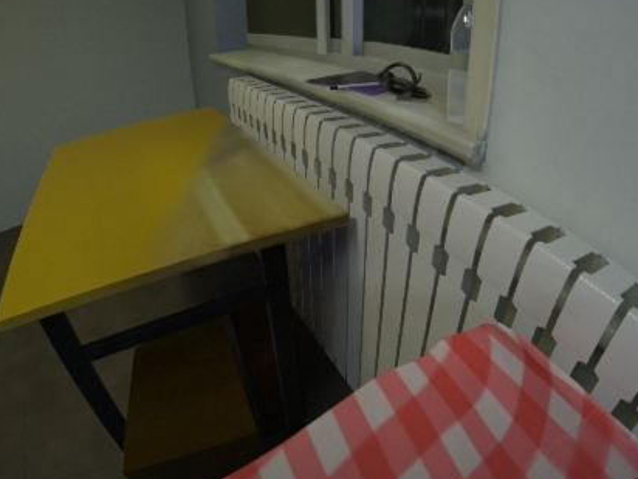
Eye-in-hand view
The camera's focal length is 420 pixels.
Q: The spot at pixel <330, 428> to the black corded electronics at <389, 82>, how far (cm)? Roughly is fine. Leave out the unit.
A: 64
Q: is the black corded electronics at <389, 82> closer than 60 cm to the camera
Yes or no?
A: no
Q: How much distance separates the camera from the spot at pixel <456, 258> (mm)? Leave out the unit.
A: 577
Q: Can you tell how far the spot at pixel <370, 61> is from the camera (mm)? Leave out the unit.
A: 1064
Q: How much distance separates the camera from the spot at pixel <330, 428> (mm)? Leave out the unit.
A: 386
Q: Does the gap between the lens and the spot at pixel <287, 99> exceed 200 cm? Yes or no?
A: no
